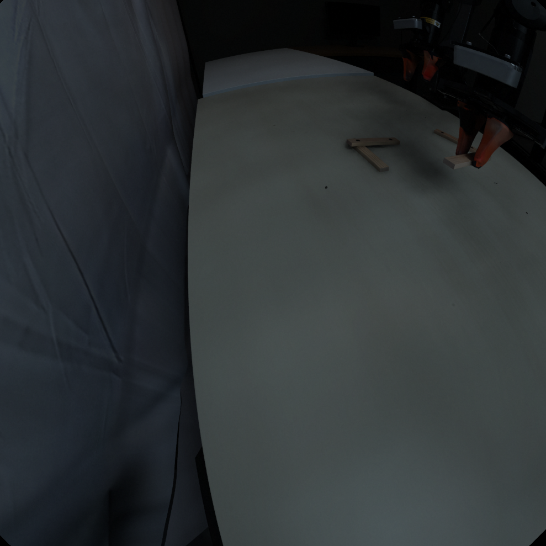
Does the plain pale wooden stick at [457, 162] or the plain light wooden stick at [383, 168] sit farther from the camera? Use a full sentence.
Depth comparison of the plain pale wooden stick at [457, 162] and the plain light wooden stick at [383, 168]: the farther is the plain light wooden stick.
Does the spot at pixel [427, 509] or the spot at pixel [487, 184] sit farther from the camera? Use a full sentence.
Depth comparison of the spot at pixel [427, 509] and the spot at pixel [487, 184]: the farther is the spot at pixel [487, 184].
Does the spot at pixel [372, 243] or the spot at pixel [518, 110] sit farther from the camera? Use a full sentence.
Depth comparison of the spot at pixel [372, 243] and the spot at pixel [518, 110]: the farther is the spot at pixel [518, 110].
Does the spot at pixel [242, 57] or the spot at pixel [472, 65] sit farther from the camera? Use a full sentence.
Depth comparison of the spot at pixel [242, 57] and the spot at pixel [472, 65]: the farther is the spot at pixel [242, 57].
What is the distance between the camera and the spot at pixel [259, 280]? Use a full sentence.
The z-distance from the camera to the spot at pixel [259, 280] is 26.5 cm.
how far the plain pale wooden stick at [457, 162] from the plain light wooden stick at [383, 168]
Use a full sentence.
The plain pale wooden stick at [457, 162] and the plain light wooden stick at [383, 168] sit about 13.1 cm from each other.
